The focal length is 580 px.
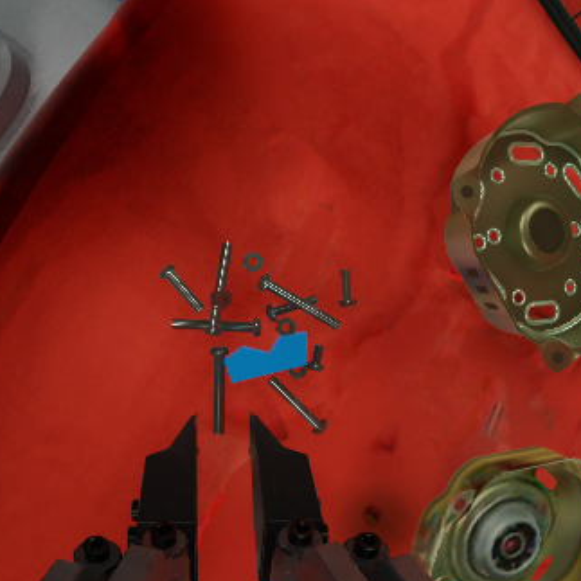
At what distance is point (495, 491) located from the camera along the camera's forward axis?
0.650 ft

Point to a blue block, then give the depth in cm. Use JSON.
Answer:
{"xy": [286, 353], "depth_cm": 18.0}

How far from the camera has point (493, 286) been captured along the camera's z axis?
0.554 feet

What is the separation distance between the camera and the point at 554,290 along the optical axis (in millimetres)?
201

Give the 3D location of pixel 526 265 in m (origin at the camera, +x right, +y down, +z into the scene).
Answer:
(0.085, -0.011, 0.197)

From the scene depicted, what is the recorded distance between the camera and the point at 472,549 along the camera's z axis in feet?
0.64

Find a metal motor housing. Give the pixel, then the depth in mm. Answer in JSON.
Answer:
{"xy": [522, 205], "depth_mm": 192}

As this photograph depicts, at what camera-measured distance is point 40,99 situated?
648 mm

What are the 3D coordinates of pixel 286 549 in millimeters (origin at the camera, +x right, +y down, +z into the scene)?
(0, 49, 102)

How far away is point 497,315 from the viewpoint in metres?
0.18

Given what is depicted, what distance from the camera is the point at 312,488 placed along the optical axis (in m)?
0.12

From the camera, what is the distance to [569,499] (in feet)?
0.67
